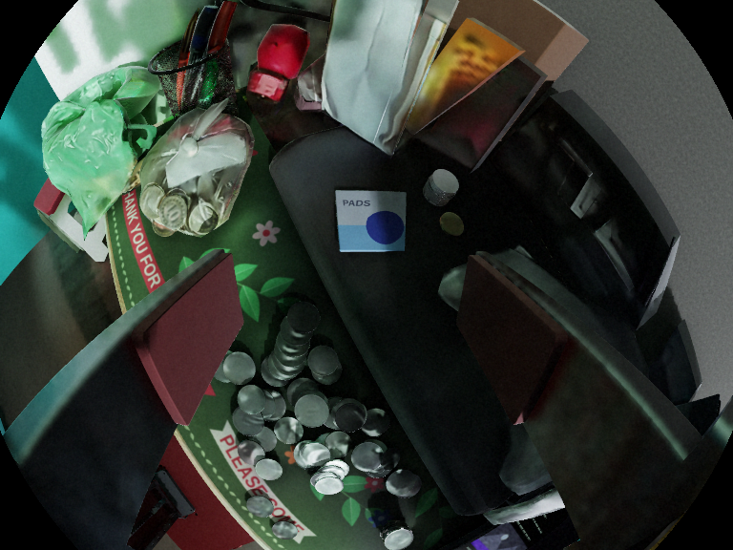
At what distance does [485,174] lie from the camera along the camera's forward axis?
0.842 feet

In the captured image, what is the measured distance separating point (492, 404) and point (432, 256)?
12.9 centimetres

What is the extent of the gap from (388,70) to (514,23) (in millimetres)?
154

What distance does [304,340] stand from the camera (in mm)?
193

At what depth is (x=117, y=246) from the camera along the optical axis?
182 mm

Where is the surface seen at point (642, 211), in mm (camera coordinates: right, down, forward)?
(243, -56, 148)

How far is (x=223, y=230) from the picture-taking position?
0.21m

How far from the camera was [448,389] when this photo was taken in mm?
181

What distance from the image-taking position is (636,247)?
0.17 m

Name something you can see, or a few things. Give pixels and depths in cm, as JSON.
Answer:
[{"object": "red marker", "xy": [219, 21], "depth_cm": 13.5}, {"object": "black mesh pen holder", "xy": [169, 72], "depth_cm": 13.5}, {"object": "silver coin", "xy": [250, 393], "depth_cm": 17.3}, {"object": "red container", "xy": [264, 89], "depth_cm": 23.0}, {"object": "green plastic bag", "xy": [99, 116], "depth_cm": 10.7}]

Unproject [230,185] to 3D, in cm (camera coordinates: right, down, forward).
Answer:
(-10.0, -6.6, 17.8)

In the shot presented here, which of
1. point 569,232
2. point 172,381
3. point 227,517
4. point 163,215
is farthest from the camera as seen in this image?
point 227,517

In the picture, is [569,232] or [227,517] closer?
[569,232]

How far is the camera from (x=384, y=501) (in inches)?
6.72

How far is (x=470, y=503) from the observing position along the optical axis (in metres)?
0.16

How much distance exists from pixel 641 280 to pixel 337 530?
36.0 centimetres

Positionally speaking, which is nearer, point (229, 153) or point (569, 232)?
point (229, 153)

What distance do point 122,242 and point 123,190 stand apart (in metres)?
0.06
